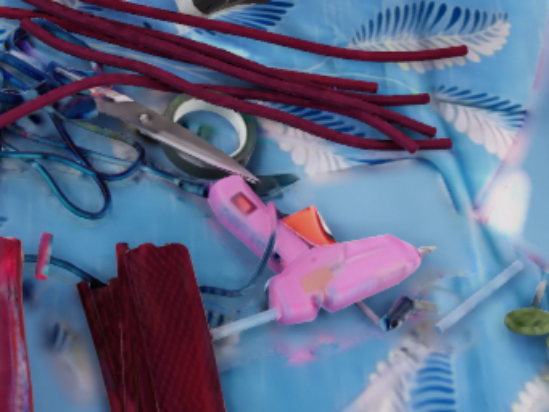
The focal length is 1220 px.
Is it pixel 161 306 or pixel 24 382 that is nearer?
pixel 24 382

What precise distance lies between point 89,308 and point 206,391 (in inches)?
3.40

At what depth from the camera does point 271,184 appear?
0.785 metres

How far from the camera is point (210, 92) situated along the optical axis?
0.784 m

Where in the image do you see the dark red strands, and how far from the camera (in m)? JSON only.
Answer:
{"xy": [363, 116], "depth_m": 0.823}

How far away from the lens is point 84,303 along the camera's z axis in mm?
703

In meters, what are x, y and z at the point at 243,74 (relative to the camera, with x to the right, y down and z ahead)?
(-0.020, -0.086, 0.810)

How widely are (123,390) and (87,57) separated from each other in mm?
223

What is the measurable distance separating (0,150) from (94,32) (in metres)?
0.117

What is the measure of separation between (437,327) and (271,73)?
7.88 inches

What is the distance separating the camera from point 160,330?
0.687m

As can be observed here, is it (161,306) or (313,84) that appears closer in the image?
(161,306)

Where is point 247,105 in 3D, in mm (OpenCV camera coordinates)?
(-18, -64, 789)

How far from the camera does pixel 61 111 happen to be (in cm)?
75.8

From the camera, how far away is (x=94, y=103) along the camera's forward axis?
0.763 m

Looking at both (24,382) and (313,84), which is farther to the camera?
(313,84)

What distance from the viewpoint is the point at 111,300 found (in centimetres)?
70.4

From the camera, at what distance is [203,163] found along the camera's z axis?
76.7cm

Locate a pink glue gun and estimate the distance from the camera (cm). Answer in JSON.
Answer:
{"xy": [374, 263], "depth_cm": 74.6}
